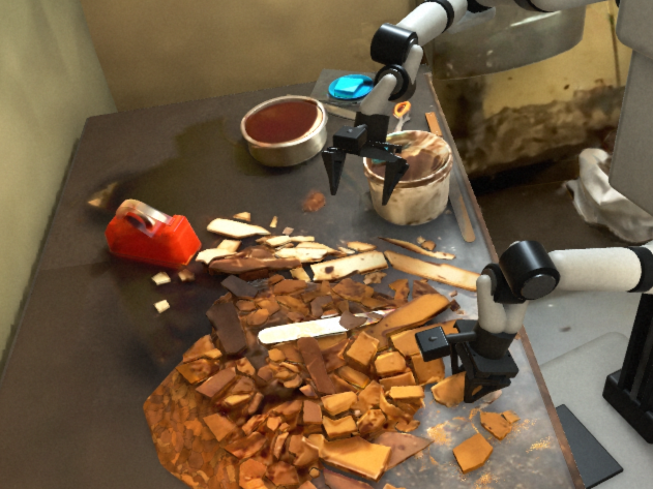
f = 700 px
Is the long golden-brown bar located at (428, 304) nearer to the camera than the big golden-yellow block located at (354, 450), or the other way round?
the big golden-yellow block
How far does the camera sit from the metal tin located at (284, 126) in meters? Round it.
approx. 1.6 m
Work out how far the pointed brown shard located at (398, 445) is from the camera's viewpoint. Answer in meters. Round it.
approx. 1.1 m
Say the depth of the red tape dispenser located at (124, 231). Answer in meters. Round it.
approx. 1.4 m
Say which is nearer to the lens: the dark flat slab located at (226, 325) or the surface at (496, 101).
the dark flat slab located at (226, 325)
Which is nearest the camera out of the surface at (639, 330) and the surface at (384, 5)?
the surface at (639, 330)
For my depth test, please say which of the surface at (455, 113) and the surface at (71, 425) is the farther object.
the surface at (455, 113)
